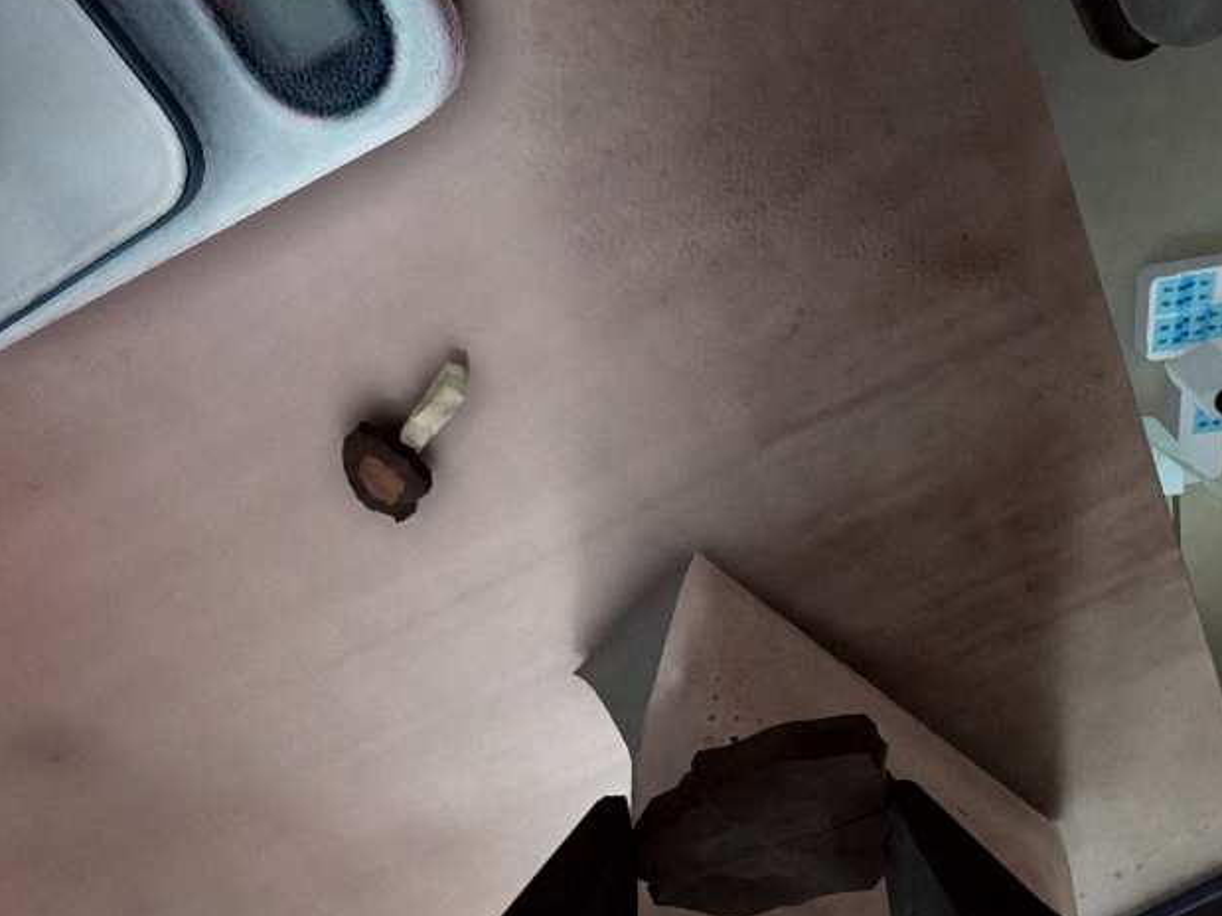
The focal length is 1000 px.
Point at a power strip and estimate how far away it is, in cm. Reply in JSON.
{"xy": [1183, 287], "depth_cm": 83.3}
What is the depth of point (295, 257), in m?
0.232
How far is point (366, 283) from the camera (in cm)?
23.7
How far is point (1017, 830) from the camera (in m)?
0.317
